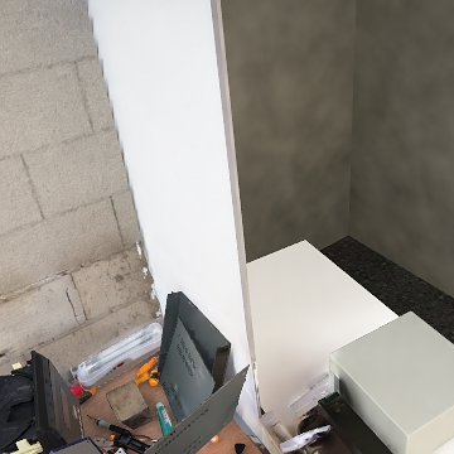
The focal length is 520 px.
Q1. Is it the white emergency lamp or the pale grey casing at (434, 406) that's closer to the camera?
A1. The pale grey casing.

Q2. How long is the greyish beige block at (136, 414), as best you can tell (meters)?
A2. Approx. 0.13 m.

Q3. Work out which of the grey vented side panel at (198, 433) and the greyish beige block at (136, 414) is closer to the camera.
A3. The grey vented side panel.

